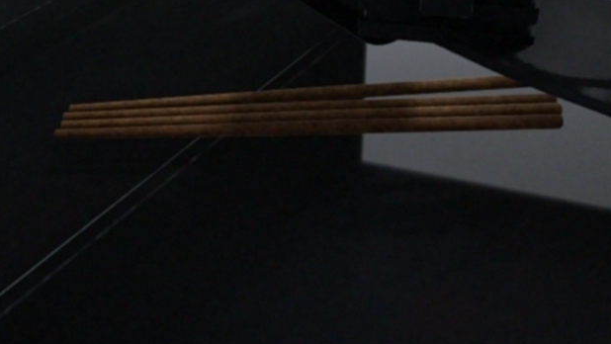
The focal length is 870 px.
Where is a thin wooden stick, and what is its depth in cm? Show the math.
Location: (381, 129)
Edge pixels: (54, 134), (563, 121)
Size in the image = sqrt((563 - 54)**2 + (134 - 121)**2) = 509 px
Actual size ~ 23.8 cm
Depth = focal length * actual size / size in the image = 870 * 23.8 / 509 = 40.7 cm
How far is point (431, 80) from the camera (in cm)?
42.7
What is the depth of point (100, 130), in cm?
40.9
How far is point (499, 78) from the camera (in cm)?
42.6
